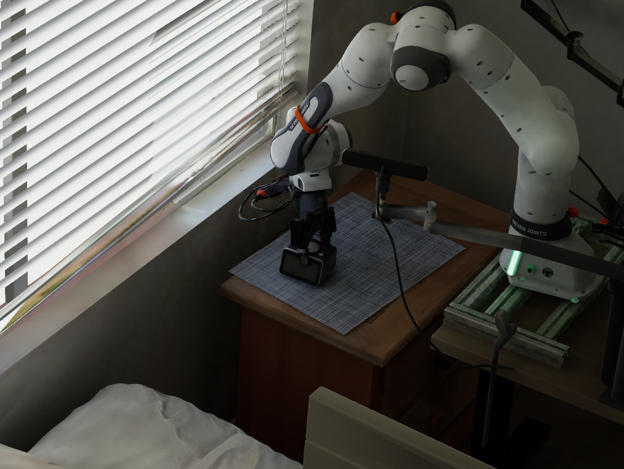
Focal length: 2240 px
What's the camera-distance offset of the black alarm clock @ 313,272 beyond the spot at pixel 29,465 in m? 0.88
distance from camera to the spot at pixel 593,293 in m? 4.76
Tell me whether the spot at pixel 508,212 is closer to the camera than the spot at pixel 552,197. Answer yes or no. no
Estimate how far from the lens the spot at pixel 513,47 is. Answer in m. 5.33
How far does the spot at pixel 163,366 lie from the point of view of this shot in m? 5.01
